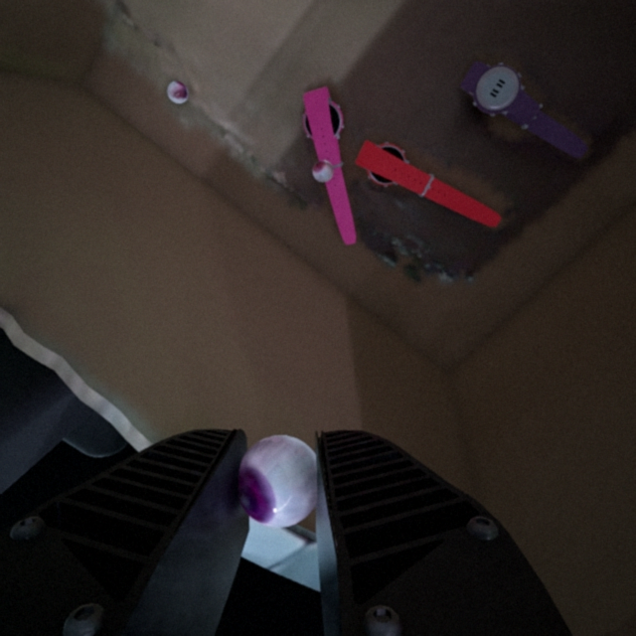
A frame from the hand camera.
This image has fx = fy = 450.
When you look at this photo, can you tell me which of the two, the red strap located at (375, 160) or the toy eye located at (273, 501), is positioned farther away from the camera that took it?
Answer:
The red strap, I'd say.
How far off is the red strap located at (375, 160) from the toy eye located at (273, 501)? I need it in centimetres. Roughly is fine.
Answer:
Estimated: 35 centimetres.
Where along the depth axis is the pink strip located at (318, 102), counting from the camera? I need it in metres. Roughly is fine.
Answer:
It's roughly 0.39 metres from the lens.
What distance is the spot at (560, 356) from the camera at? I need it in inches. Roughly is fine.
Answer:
Somewhere near 13 inches.
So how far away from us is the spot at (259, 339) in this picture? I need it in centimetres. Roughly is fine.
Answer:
Looks like 29 centimetres.
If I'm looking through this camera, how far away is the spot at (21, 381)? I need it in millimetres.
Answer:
It's roughly 404 millimetres from the lens.
